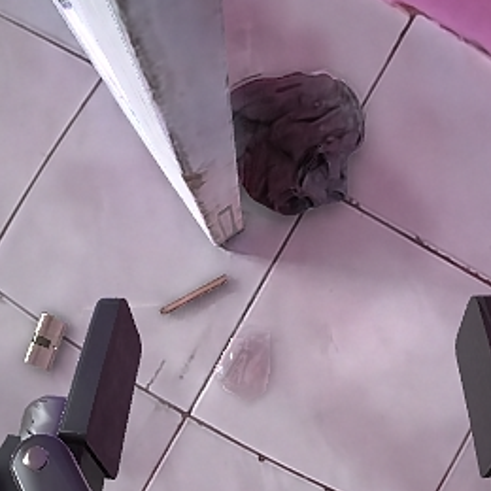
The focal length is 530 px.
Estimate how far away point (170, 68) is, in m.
0.192
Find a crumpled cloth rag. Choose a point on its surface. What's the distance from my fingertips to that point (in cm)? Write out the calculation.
Where the fingertips would meet: at (297, 289), depth: about 13.4 cm
Crumpled cloth rag: at (299, 170), depth: about 58.4 cm
Ahead = object depth - fingertip depth = 58.4 - 13.4 = 45.0 cm
Right of the fingertips: about 0.1 cm
Down from the fingertips: about -7.7 cm
Total distance = sqrt(ahead^2 + right^2 + down^2) = sqrt(45.0^2 + 0.1^2 + (-7.7)^2) = 45.7 cm
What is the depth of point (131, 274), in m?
0.581
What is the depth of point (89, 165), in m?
0.600
